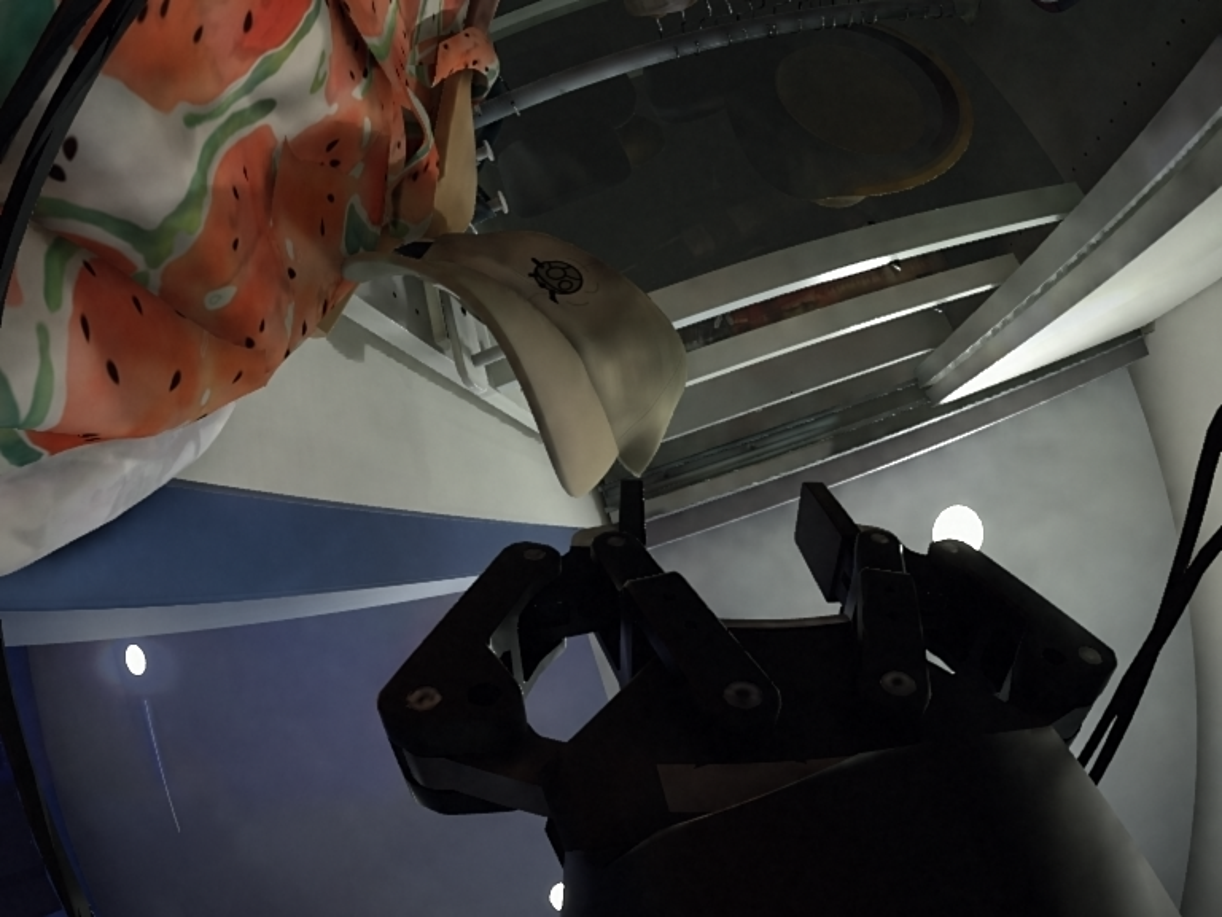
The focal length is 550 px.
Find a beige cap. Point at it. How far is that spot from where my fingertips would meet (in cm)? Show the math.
Where the fingertips would meet: pixel (720, 506), depth ~ 17.4 cm
Beige cap: pixel (557, 317), depth ~ 23.3 cm
Forward = object depth - fingertip depth = 23.3 - 17.4 = 5.9 cm
Right of the fingertips ~ -5.8 cm
Down from the fingertips ~ -7.7 cm
Distance = sqrt(forward**2 + right**2 + down**2) = sqrt(5.9**2 + (-5.8)**2 + (-7.7)**2) = 11.3 cm
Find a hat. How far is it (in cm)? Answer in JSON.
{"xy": [879, 172], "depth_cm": 48.0}
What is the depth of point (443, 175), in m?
0.301
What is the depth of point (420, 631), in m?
1.598
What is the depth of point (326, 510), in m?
0.275
